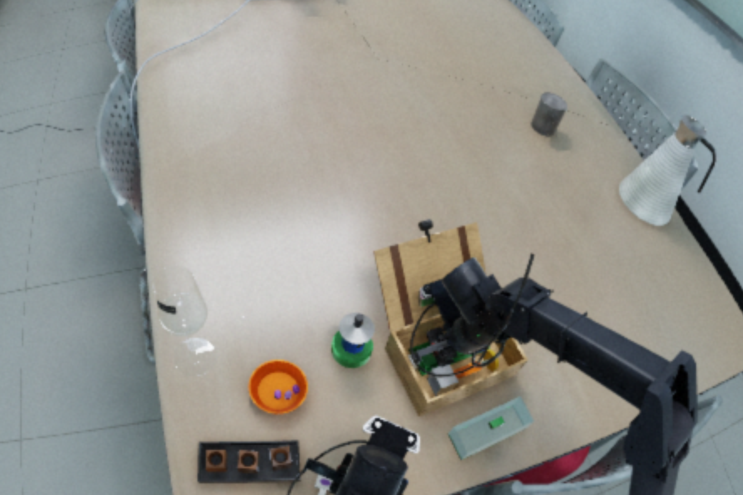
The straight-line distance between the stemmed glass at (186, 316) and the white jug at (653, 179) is one hundred ten centimetres.
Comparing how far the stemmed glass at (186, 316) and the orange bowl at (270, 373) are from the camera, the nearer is the stemmed glass.
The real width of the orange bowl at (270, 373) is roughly nine centimetres.
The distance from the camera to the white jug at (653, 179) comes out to one hundred seven centimetres.
